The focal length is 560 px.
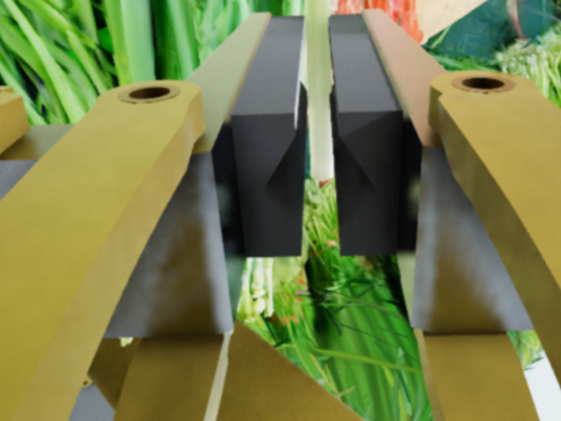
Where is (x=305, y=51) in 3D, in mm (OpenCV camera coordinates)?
(13, -83, 289)

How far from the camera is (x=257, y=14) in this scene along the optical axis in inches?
4.83

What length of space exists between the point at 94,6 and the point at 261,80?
0.143m

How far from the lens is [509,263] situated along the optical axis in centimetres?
3.2

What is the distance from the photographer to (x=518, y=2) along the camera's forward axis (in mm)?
1305

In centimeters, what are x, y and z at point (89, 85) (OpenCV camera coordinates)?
(-6.8, -4.5, 20.4)

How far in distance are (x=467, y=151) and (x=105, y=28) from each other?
0.185 m

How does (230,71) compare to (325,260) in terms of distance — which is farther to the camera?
(325,260)

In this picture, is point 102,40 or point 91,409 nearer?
point 102,40

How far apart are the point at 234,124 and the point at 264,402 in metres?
0.509

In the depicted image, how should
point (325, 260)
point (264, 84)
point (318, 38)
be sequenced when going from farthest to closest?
point (325, 260) > point (318, 38) > point (264, 84)

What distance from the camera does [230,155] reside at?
65 mm

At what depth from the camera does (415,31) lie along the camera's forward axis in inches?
16.10

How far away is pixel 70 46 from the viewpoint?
19.9cm

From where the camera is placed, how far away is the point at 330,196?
991mm

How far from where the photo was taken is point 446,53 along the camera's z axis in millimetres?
1146

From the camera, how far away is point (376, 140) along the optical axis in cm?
6.6

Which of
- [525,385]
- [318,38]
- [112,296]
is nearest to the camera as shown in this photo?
[112,296]

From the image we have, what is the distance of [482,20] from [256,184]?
130.3 cm

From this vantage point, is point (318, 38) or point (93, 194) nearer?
point (93, 194)

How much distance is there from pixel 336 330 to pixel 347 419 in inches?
15.65

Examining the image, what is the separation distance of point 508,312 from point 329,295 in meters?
0.922

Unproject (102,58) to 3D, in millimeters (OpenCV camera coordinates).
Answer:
(-62, -53, 199)
